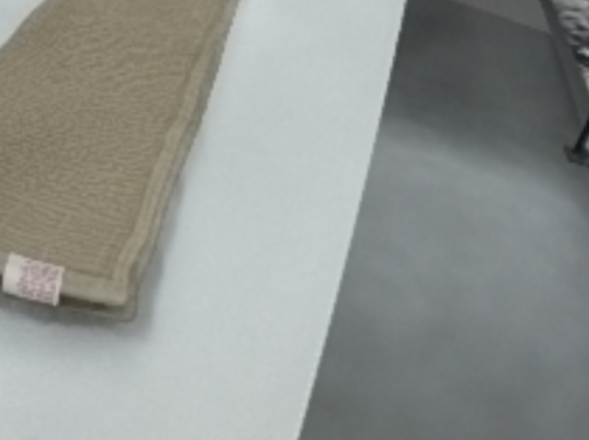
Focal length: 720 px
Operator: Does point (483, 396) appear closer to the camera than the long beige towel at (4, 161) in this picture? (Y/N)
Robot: N
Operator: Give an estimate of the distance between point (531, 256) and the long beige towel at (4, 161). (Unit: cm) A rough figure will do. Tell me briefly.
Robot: Roughly 170 centimetres.
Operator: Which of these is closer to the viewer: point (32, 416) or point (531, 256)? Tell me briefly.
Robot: I'd say point (32, 416).
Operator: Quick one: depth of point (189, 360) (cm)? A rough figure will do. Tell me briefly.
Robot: Roughly 34 centimetres.
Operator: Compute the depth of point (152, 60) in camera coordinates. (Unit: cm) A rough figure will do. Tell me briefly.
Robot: About 54 centimetres from the camera.
